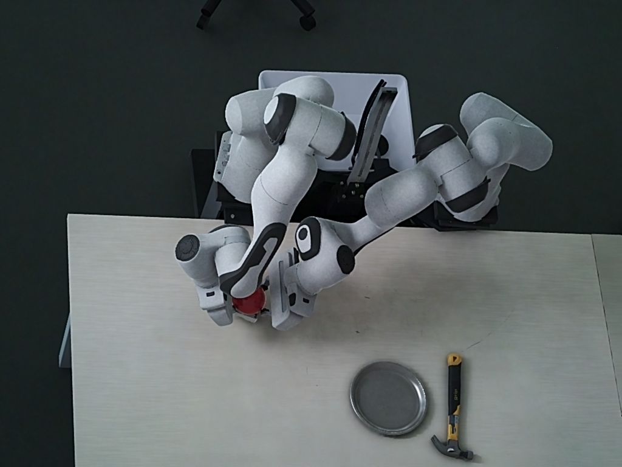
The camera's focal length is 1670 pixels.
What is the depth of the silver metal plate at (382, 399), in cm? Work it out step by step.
True size ≈ 20.2 cm
Edge pixels: (360, 369), (417, 426)
Size in pixels = √((417 − 360)² + (426 − 369)²) = 81 px
Distance = focal length × true size ÷ size in pixels = 1670 × 20.2 ÷ 81 = 416.5 cm
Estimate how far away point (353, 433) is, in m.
4.16
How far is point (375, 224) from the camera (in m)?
4.01
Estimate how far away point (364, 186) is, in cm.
458.3
